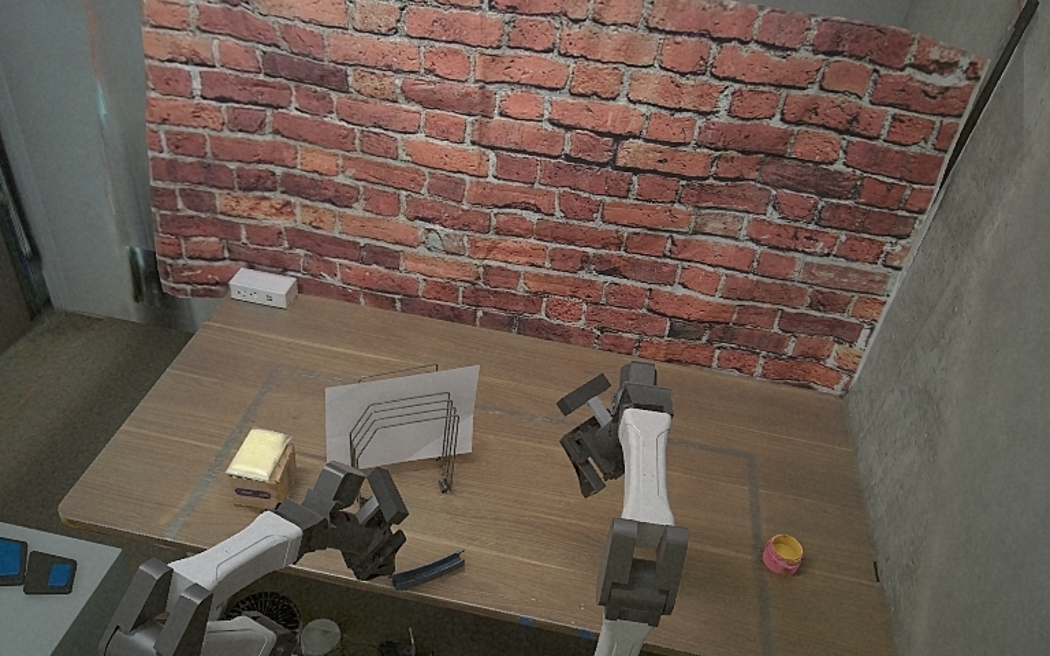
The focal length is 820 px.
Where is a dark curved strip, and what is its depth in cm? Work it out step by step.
Pixel: (416, 574)
Opposite edges: (392, 584), (462, 559)
Size in pixels = sqrt((462 - 392)^2 + (584 - 559)^2) = 74 px
Physical size: about 13.0 cm
Depth = focal length * physical size / size in pixels = 820 * 13.0 / 74 = 144.1 cm
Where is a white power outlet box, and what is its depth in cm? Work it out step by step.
Pixel: (248, 283)
Opposite edges: (229, 282), (296, 294)
Size in pixels = sqrt((296 - 229)^2 + (294 - 282)^2) = 68 px
Physical size: about 15.3 cm
Depth = focal length * physical size / size in pixels = 820 * 15.3 / 68 = 184.5 cm
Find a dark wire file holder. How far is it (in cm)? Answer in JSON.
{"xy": [445, 487], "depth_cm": 155.9}
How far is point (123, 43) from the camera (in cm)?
244.6
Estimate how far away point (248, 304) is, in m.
1.945
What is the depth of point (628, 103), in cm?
158.3
